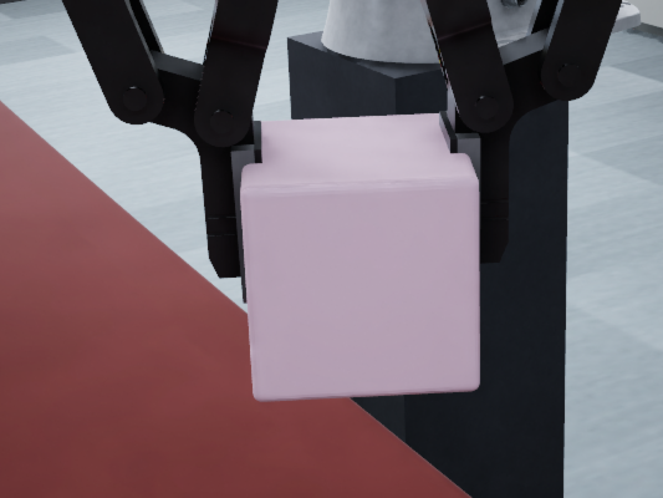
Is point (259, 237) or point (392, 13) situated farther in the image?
point (392, 13)

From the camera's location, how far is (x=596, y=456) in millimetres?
2031

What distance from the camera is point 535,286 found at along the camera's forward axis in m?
1.089

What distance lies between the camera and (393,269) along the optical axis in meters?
0.328

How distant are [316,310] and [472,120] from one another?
5.3cm

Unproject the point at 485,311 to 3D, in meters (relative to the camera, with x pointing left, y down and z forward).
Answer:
(-0.107, 0.044, 1.072)

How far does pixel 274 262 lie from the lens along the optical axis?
32.6 cm

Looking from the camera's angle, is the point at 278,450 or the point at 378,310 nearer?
the point at 378,310

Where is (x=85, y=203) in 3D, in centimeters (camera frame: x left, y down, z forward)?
(12.3, -2.3, 77.3)

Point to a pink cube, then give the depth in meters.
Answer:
(387, 240), 0.325 meters

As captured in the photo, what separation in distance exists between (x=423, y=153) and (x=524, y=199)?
73.1 centimetres

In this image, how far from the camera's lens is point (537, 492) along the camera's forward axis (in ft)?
3.778

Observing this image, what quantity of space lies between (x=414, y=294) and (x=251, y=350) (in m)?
0.037

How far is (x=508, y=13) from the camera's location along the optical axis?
1012 mm

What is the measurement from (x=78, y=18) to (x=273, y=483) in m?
0.227

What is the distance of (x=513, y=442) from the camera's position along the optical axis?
1123 mm

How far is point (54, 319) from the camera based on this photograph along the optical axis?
64.1 cm
